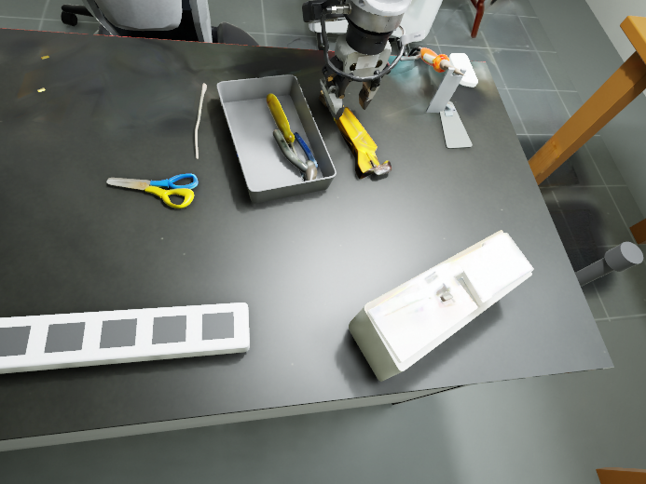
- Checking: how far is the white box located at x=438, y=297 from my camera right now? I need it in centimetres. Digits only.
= 45.9
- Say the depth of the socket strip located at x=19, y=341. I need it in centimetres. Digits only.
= 42.0
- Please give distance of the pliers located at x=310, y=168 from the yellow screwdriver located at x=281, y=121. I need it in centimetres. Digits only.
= 9.9
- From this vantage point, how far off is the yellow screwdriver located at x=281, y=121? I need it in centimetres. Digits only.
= 62.7
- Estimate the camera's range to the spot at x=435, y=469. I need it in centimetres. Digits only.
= 118.8
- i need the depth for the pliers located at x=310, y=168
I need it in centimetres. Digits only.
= 59.3
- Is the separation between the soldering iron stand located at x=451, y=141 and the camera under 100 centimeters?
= yes
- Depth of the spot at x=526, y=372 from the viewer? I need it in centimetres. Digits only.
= 52.8
